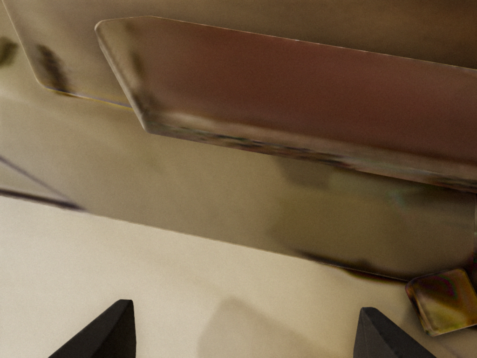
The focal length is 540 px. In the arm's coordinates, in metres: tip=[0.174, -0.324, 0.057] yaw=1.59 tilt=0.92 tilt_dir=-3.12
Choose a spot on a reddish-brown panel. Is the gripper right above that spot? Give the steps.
Reddish-brown panel: at (228, 76)
Going straight down, the gripper lands at: (241, 348)
Gap right in the picture ~ -0.005 m
Gap up in the picture ~ 0.040 m
Picture right, in the arm's axes = (cos(yaw), sin(yaw)) = (cos(1.59), sin(1.59)) = (-0.019, 1.000)
Picture up, in the arm's axes = (-sin(yaw), cos(yaw)) = (-1.000, -0.019)
Move = gap right * picture right + gap up * picture up = -0.005 * (-0.019, 1.000) + 0.040 * (-1.000, -0.019) = (-0.040, -0.006) m
Goal = tip + move = (0.174, -0.324) + (-0.040, -0.006) = (0.134, -0.330) m
Length of the move = sqrt((-0.040)**2 + (-0.006)**2) = 0.040 m
Lined up (within 0.02 m)? 0.040 >= 0.02, so no
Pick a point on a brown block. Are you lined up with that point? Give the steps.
Brown block: at (446, 305)
Going straight down, the gripper lands at: (241, 348)
Gap right in the picture ~ 0.051 m
Gap up in the picture ~ 0.011 m
Picture right, in the arm's axes = (cos(yaw), sin(yaw)) = (cos(1.59), sin(1.59)) = (-0.019, 1.000)
Picture up, in the arm's axes = (-sin(yaw), cos(yaw)) = (-1.000, -0.019)
Move = gap right * picture right + gap up * picture up = 0.051 * (-0.019, 1.000) + 0.011 * (-1.000, -0.019) = (-0.012, 0.051) m
Goal = tip + move = (0.174, -0.324) + (-0.012, 0.051) = (0.162, -0.273) m
Length of the move = sqrt((-0.012)**2 + 0.051**2) = 0.052 m
Lined up (within 0.02 m)? 0.052 >= 0.02, so no
